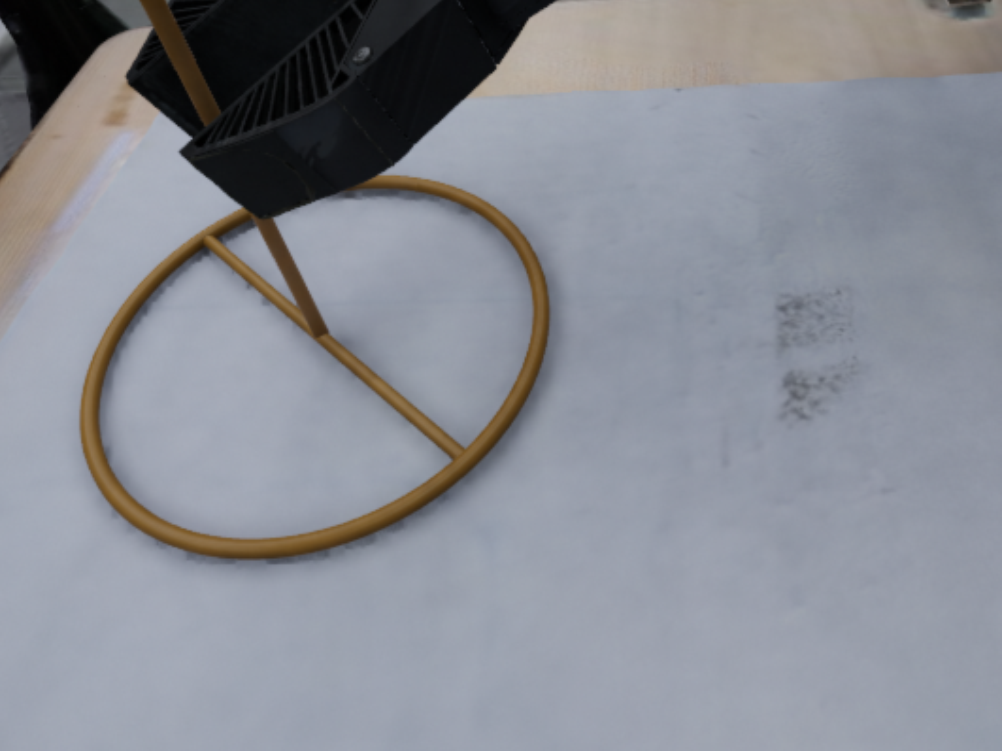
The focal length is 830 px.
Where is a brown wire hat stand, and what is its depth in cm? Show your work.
Pixel: (155, 525)
Edges: (284, 239), (355, 539)
Apparent span = sqrt((355 - 284)**2 + (539 - 239)**2) = 308 px
Real span ~ 9.2 cm
Depth = focal length * real span / apparent span = 830 * 9.2 / 308 = 24.8 cm
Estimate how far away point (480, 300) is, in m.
0.291
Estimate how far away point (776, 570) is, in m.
0.216
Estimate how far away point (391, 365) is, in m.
0.277
